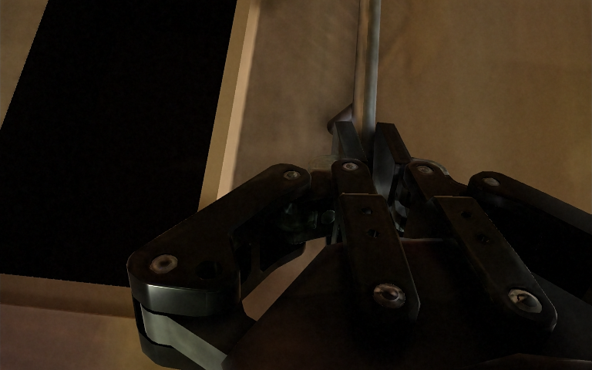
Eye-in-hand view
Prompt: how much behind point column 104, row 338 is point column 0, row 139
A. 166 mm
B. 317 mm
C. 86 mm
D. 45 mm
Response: B

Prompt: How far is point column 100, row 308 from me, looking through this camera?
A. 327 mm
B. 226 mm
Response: A

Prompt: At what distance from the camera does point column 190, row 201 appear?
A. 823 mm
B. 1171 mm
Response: A

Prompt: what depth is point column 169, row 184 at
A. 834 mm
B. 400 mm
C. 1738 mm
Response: A

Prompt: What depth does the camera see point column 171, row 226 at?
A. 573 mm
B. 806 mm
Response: B

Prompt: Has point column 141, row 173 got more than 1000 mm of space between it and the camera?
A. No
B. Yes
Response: A

